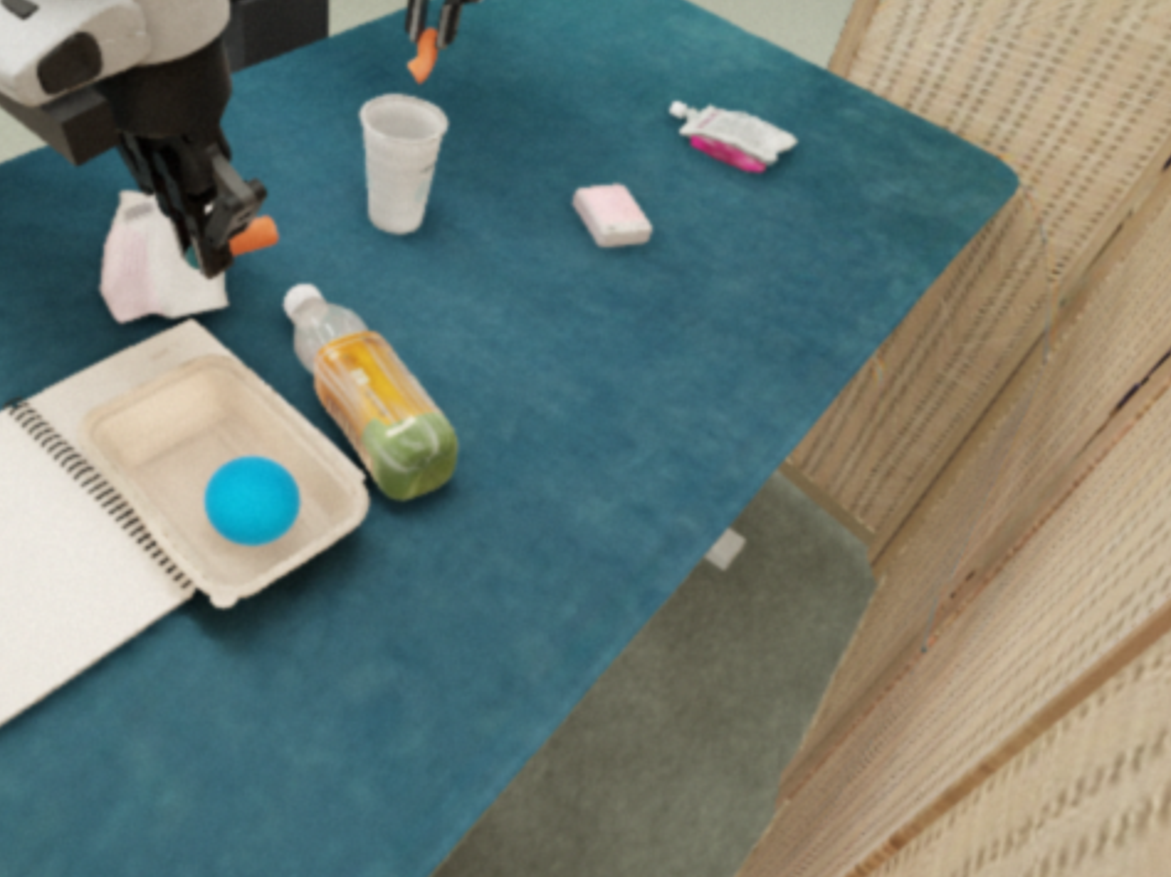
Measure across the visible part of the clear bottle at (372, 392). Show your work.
True size: about 6.7 cm
Endpoints: (334, 419), (407, 369)
Size in pixels = sqrt((407 - 334)^2 + (419 - 369)^2) = 88 px
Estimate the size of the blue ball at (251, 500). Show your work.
True size: about 6.1 cm
Endpoints: (202, 500), (300, 500)
Size in pixels = 300 - 202 = 98 px
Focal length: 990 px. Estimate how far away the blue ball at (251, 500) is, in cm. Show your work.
Depth = focal length * true size / size in pixels = 990 * 6.1 / 98 = 61.6 cm
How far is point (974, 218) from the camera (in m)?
1.117
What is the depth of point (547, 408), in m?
0.811
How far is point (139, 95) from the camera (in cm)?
50.0
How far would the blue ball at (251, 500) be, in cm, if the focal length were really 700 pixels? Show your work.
Depth = focal length * true size / size in pixels = 700 * 6.1 / 98 = 43.6 cm
